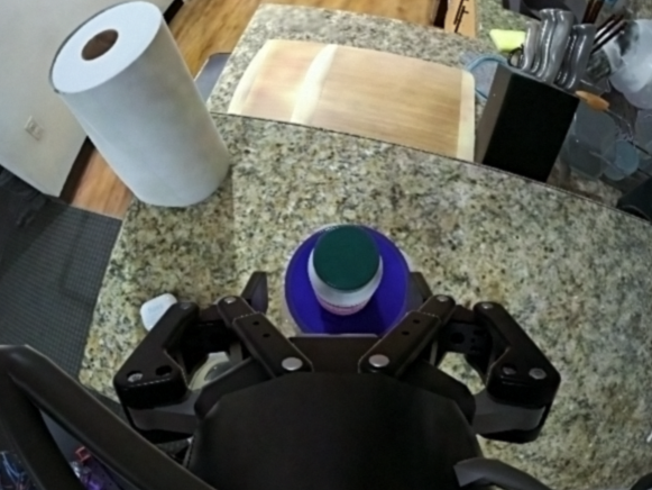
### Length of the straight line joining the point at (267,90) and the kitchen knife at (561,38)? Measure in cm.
roughly 55.6 centimetres

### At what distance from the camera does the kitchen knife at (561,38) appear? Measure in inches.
The depth is 16.6 inches.

